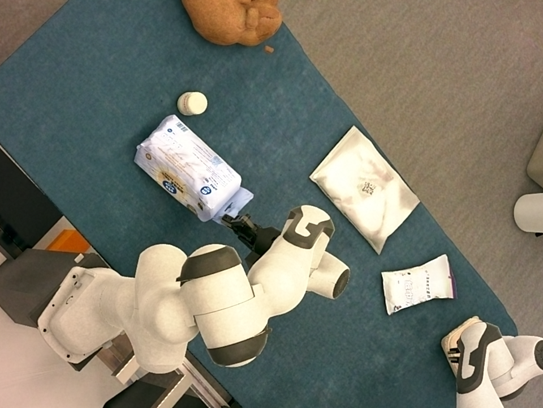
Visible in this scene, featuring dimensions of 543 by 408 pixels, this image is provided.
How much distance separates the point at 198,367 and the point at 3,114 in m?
1.308

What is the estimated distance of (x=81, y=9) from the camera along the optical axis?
2.836 m

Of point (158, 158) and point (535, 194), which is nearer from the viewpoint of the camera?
point (158, 158)

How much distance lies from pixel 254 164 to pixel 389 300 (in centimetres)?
51.7

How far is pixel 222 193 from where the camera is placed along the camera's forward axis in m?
2.816

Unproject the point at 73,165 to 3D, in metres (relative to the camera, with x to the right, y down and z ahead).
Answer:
(-0.440, -0.086, 2.826)

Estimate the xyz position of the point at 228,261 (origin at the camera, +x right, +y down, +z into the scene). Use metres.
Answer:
(-0.075, 0.100, 2.212)

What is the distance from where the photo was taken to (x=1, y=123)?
274.6cm

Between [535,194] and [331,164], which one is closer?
[331,164]

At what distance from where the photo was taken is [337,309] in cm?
316.9

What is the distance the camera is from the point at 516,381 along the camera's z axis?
109.32 inches

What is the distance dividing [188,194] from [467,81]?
5.746ft

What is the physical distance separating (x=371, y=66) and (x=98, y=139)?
1.481m

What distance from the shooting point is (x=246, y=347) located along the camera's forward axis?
7.250 feet

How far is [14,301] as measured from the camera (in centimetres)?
313.7

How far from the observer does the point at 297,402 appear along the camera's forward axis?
311.1cm

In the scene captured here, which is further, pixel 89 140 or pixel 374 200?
pixel 374 200
